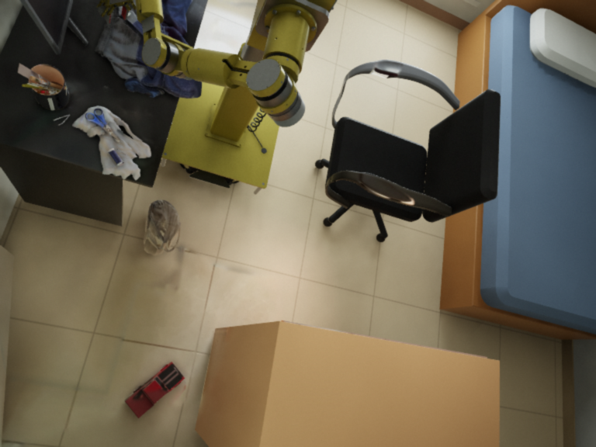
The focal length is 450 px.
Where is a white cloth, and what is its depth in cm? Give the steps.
Position in the image: (131, 143)
Opposite edges: (81, 116), (139, 172)
Size in pixels = sqrt((139 - 81)^2 + (172 - 116)^2) = 81 px
Physical size: about 24.7 cm
Distance from the camera = focal length * physical size / size in pixels = 450 * 24.7 / 81 = 137.2 cm
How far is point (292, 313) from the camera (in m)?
2.318
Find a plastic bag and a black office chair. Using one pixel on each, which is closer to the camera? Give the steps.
Plastic bag: pixel (164, 228), depth: about 190.2 cm
Black office chair: pixel (369, 154), depth: about 217.3 cm
Compare the depths: 190.2 < 217.3
Closer to the camera: plastic bag
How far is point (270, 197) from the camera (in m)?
2.432
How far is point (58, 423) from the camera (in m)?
1.845
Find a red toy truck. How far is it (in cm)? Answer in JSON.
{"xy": [140, 396], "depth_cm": 192.4}
